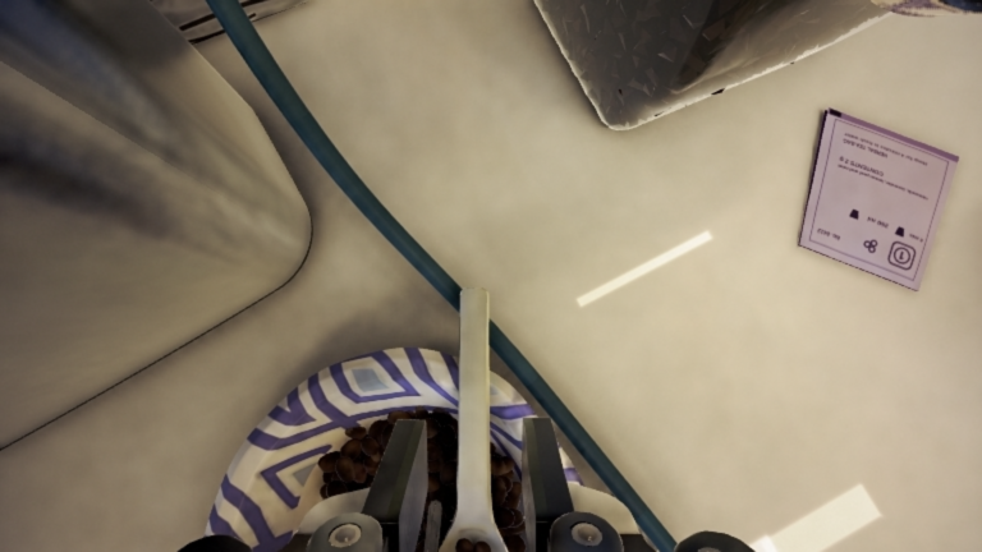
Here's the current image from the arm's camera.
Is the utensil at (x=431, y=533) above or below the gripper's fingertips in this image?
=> Below
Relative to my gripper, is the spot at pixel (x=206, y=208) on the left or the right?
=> Left
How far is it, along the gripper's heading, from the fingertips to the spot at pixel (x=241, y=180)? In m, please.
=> 0.058 metres
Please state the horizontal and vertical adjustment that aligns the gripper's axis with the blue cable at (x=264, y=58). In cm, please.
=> Left 6.5 centimetres, up 10.6 centimetres
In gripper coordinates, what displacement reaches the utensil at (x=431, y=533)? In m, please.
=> Left 0.021 metres, down 0.074 metres, forward 0.053 metres
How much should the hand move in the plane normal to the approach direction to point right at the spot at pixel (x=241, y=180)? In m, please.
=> Left 0.086 metres, up 0.069 metres
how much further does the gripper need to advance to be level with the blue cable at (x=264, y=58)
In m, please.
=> 0.040 metres
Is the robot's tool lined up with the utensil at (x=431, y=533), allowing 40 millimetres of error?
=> No
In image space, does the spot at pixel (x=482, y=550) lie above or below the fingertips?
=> Below
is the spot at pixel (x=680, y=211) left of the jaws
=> No
